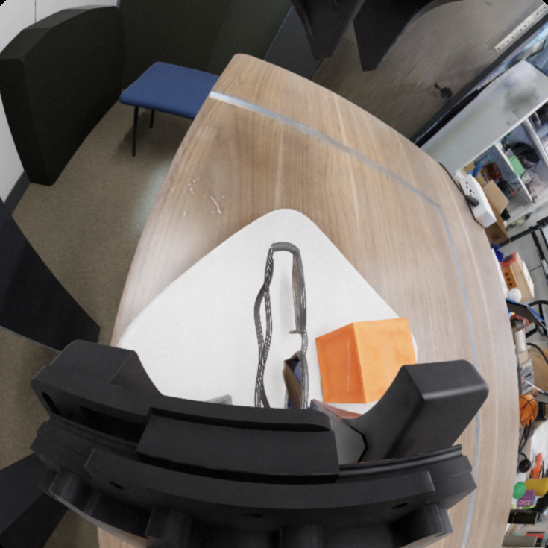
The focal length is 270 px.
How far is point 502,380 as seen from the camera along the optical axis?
34.6 centimetres

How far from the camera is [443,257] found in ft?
1.227

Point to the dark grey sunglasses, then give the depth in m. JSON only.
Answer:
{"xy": [300, 389], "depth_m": 0.147}

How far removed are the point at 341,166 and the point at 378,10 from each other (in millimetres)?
223

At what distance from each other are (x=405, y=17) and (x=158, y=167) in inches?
53.98

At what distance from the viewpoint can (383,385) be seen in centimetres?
15.2

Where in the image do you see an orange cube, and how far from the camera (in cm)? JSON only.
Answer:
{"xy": [361, 373], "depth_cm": 15.1}

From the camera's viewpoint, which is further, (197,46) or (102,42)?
(197,46)

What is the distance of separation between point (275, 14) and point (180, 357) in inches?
66.26

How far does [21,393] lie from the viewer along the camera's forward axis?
0.601 meters

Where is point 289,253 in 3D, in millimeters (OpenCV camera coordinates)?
(13, -17, 222)

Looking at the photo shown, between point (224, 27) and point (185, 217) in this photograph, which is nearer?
point (185, 217)

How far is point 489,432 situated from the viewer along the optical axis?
0.280 metres

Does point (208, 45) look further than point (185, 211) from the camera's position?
Yes

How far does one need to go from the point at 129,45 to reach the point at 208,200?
1.801 m

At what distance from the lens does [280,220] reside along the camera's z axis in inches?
8.71

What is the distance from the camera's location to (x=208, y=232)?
214mm

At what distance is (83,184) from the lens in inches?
39.94

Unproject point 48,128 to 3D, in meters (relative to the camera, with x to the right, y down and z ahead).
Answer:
(-0.960, -0.622, 0.717)
